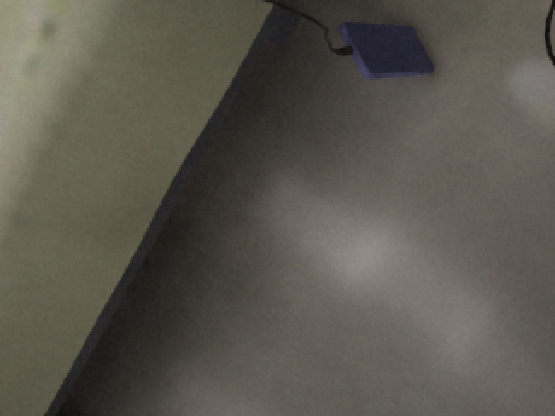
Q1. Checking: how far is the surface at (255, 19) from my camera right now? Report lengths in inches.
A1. 21.2

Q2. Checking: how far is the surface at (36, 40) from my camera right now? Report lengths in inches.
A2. 15.3

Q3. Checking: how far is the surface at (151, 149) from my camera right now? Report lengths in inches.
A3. 21.5

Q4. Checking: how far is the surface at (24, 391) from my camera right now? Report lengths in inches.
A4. 25.7

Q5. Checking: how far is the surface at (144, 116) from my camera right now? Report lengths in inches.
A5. 19.8

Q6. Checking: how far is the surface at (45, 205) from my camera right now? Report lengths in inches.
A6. 18.9

